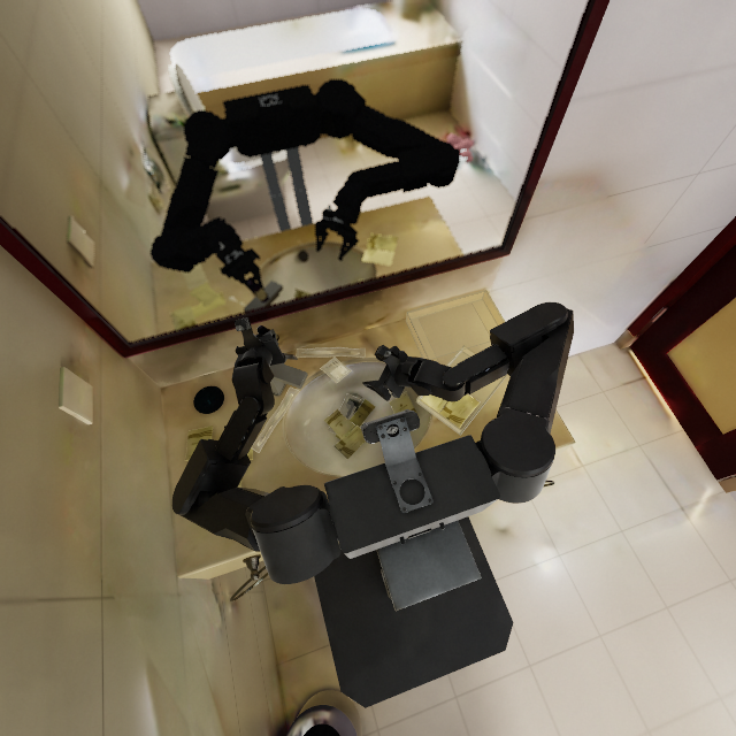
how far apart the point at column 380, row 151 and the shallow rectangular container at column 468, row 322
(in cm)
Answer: ~60.7 centimetres
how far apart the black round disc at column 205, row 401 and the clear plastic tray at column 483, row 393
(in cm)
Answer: ~80.8 centimetres
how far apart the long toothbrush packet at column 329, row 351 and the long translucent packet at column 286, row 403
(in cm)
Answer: ~20.5 centimetres
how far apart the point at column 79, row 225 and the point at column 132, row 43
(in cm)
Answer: ~32.4 centimetres
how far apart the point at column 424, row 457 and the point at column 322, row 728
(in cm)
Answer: ~137.0 centimetres
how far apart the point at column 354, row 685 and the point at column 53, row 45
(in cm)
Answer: ~165.8 centimetres
